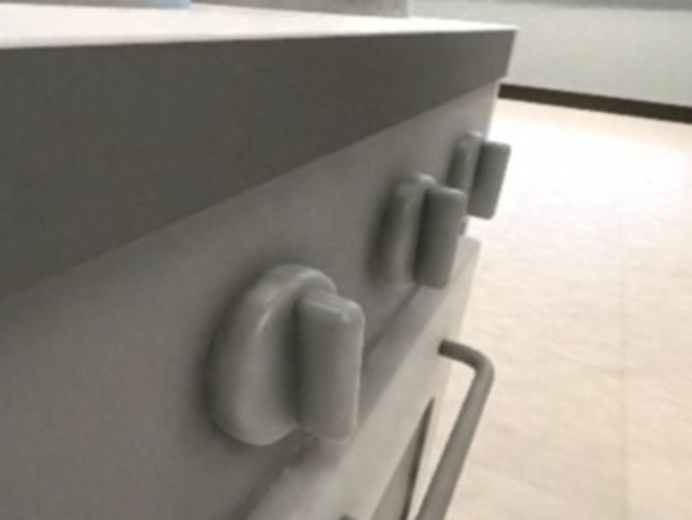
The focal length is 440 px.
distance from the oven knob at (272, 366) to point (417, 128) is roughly 9.5cm
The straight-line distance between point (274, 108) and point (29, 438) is 5.3cm.
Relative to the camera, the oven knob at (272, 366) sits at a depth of 7.7cm.
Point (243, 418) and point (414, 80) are 9.0cm apart.
